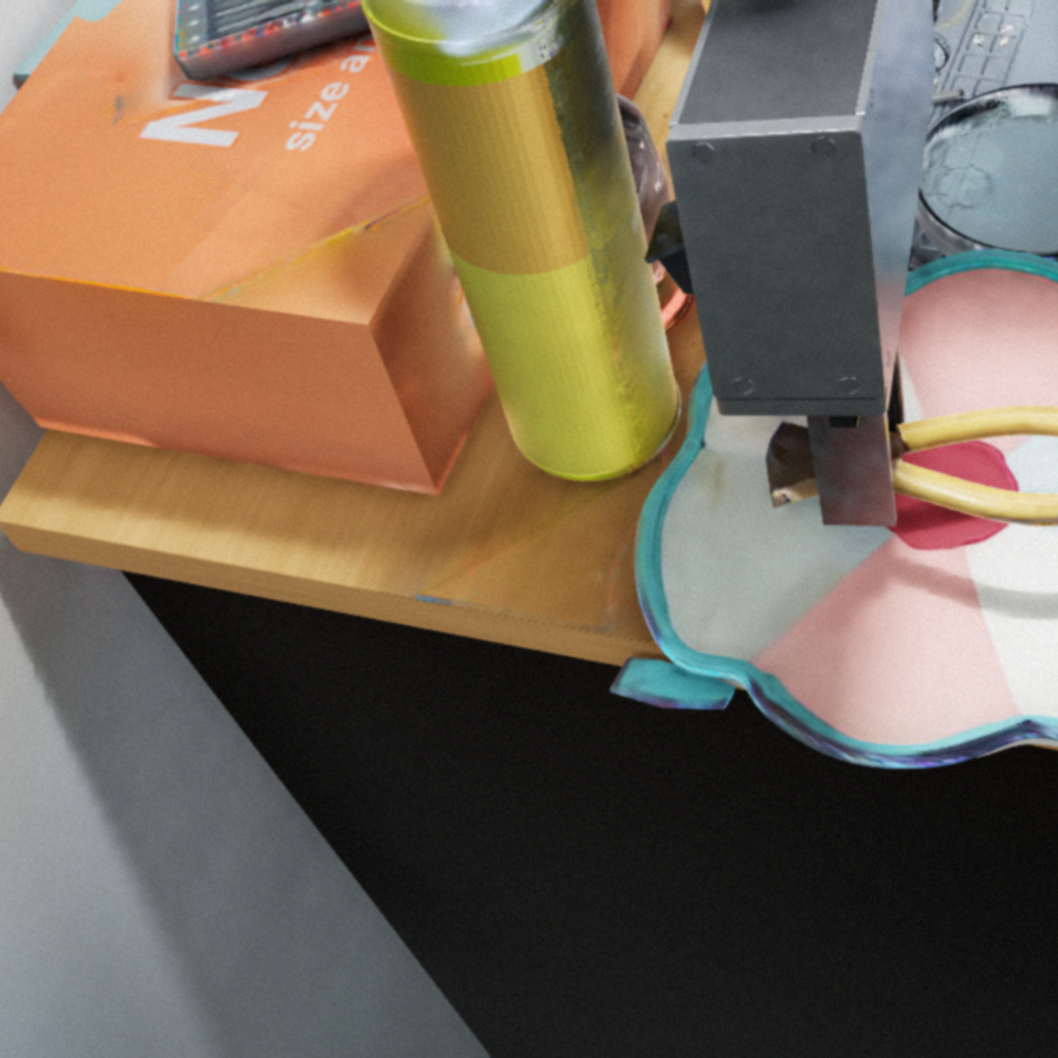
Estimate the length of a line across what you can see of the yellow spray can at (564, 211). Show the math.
Actual size ≈ 6.4 cm
Edge pixels: (449, 252), (634, 187)
Apparent size = √((634 - 449)² + (252 - 187)²) = 196 px
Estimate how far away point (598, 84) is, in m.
0.47
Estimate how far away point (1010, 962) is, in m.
0.77
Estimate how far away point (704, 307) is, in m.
0.38
